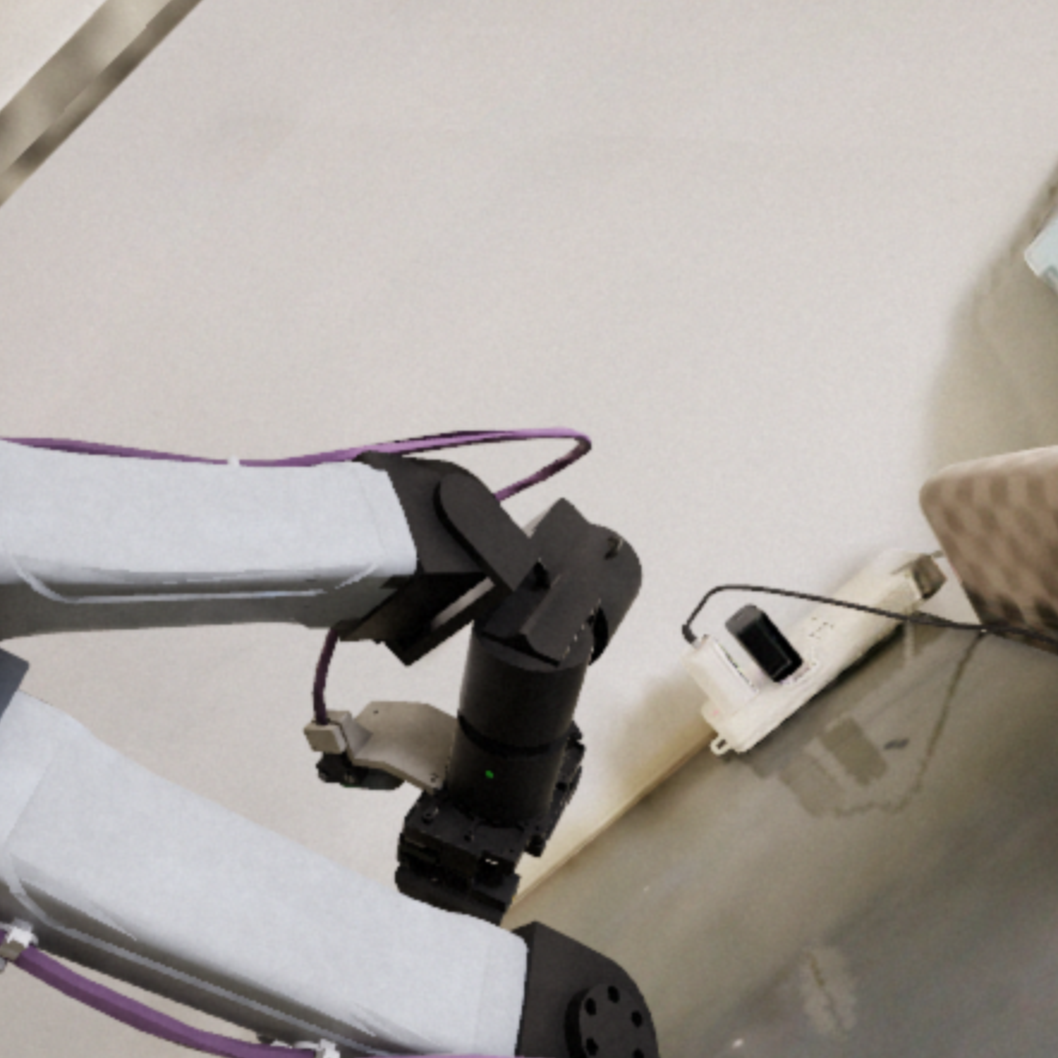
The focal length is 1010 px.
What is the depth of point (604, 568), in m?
0.51
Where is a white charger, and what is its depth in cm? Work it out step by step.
Position in the image: (719, 685)
Edge pixels: (697, 648), (744, 705)
Apparent size = sqrt((744 - 697)**2 + (705 - 648)**2) = 74 px
True size ~ 5.8 cm
Depth = focal length * true size / apparent size = 1010 * 5.8 / 74 = 79.2 cm
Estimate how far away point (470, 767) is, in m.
0.49
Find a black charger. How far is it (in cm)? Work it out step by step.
Position in the image: (750, 623)
Edge pixels: (737, 611), (790, 674)
Apparent size = sqrt((790 - 737)**2 + (674 - 611)**2) = 82 px
True size ~ 6.6 cm
Depth = focal length * true size / apparent size = 1010 * 6.6 / 82 = 81.3 cm
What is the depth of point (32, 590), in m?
0.31
